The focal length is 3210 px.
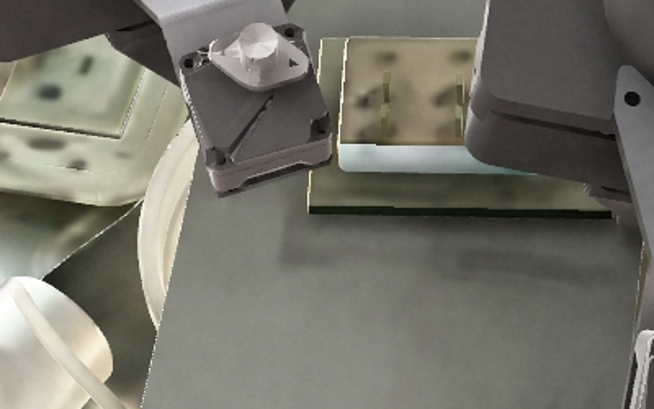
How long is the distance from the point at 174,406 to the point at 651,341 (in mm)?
144

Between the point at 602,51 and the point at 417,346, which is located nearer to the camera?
the point at 602,51

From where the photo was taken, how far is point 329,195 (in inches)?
29.60

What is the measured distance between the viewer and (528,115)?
65.2 cm

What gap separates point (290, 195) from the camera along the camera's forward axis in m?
0.758

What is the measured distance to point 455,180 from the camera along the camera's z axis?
0.753 metres

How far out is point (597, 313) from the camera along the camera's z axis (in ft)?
2.401

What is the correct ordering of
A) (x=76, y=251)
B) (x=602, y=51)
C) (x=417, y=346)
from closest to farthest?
(x=602, y=51), (x=417, y=346), (x=76, y=251)

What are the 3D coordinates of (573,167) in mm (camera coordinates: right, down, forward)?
(51, -8, 670)

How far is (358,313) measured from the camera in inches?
28.94

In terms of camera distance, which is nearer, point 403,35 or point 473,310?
point 473,310

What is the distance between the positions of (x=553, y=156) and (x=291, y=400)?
94 mm

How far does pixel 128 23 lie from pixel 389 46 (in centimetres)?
8.9

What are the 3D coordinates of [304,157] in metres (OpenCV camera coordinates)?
(-0.004, -0.009, 0.643)

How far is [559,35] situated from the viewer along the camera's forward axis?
656 mm

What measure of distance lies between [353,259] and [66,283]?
0.135 metres

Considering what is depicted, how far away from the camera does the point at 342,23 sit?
2.595 ft
